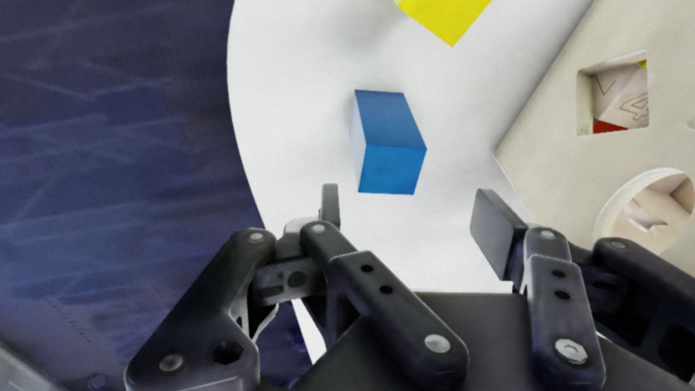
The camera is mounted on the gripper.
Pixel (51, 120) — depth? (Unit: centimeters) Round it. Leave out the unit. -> 102
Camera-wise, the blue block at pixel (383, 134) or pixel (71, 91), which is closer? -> blue block at pixel (383, 134)
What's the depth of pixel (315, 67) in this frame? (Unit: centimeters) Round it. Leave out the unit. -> 22
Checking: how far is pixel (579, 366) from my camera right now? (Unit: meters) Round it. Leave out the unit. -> 0.07
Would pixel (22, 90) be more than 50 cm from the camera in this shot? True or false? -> True
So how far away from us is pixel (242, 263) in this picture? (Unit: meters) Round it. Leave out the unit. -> 0.10
